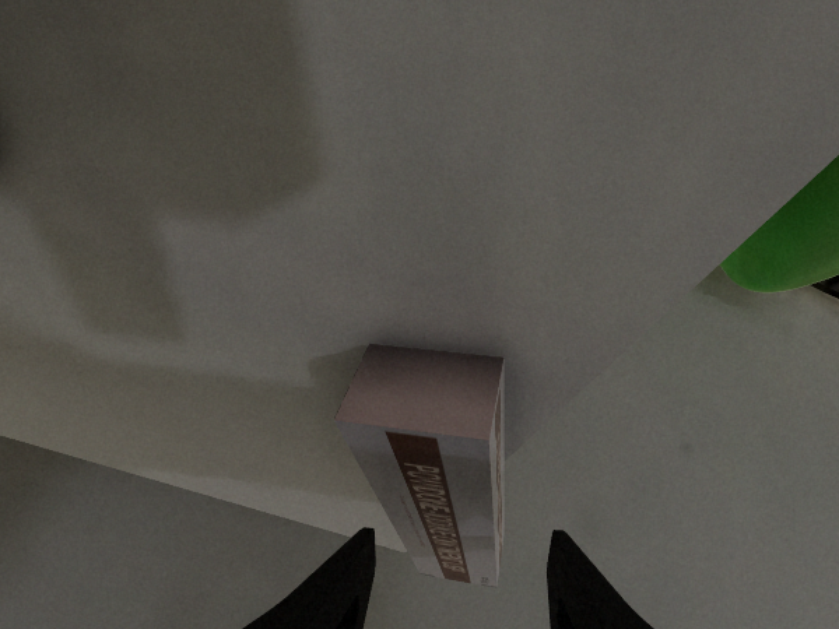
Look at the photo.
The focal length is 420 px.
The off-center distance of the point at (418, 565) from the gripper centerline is 0.018 meters left.
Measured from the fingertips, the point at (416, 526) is 0.018 meters away.
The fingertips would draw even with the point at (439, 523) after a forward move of 0.007 meters.
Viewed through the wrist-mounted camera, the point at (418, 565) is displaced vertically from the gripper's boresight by 0.042 meters down.
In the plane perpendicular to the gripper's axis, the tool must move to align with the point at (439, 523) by 0.007 meters left and 0.001 meters up.
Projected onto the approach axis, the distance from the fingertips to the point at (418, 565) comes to 0.032 meters.
